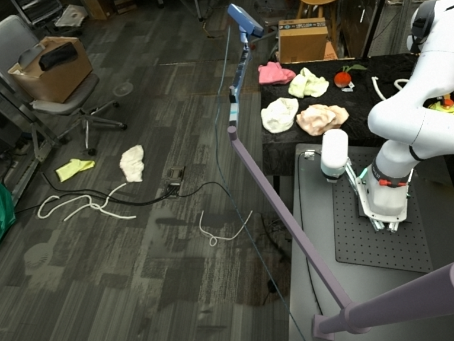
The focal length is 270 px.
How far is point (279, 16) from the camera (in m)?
2.653
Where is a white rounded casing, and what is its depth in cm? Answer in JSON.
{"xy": [335, 167], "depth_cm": 91.5}
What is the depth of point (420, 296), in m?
0.241
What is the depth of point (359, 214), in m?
0.966
